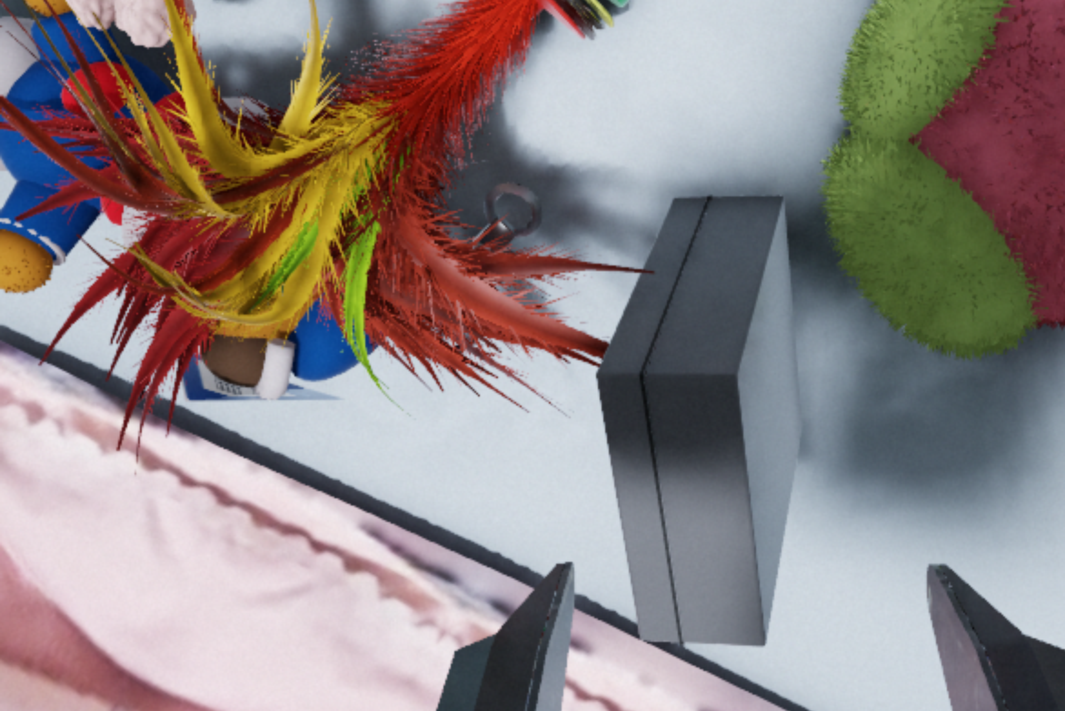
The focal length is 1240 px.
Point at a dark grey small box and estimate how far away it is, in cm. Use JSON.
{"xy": [718, 384], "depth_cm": 23.5}
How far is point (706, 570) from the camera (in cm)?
25.7
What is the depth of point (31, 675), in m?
0.354
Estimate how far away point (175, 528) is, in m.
0.356
